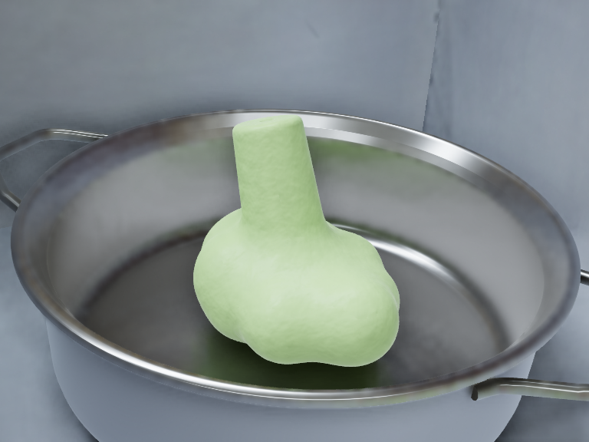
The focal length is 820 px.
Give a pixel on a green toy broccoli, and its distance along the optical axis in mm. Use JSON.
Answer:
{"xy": [302, 275], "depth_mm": 138}

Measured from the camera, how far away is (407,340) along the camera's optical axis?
0.510ft

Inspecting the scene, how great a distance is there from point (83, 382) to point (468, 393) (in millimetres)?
56

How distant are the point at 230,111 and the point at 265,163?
0.04 m

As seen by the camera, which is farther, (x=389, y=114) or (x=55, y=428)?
(x=389, y=114)

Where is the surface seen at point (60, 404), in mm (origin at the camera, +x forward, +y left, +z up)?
(140, 40, -31)

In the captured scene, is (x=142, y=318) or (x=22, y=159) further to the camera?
(x=22, y=159)

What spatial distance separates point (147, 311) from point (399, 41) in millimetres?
102

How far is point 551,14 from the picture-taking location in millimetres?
182

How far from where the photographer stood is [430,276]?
0.17m

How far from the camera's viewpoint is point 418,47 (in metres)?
0.22

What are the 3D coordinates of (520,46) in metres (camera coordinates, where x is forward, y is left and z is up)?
(0.192, -0.054, 0.041)

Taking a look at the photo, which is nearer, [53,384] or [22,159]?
[53,384]

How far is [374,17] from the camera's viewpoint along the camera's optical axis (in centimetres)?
20.8

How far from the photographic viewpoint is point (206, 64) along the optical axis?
7.60 inches

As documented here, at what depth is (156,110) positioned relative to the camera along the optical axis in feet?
0.63

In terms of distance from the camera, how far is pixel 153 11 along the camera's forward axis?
0.18 m

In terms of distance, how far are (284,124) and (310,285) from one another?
2.7 cm
